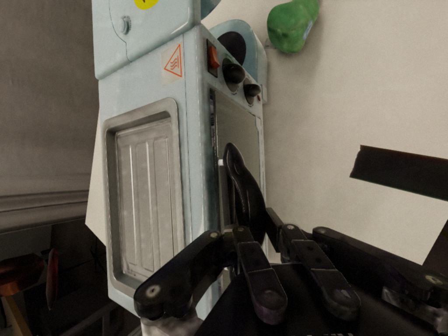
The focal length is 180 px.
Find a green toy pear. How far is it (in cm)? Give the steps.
Pixel: (295, 28)
Endpoints: (270, 11), (309, 30)
Size in the image = sqrt((309 - 270)^2 + (30 - 11)^2) = 43 px
Actual size ≈ 6.5 cm
Depth = focal length * actual size / size in the image = 180 * 6.5 / 43 = 27.2 cm
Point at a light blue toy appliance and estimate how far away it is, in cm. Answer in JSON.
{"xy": [136, 34], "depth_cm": 19.3}
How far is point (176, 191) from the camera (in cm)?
17.4
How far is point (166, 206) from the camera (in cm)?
19.6
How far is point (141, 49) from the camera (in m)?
0.190
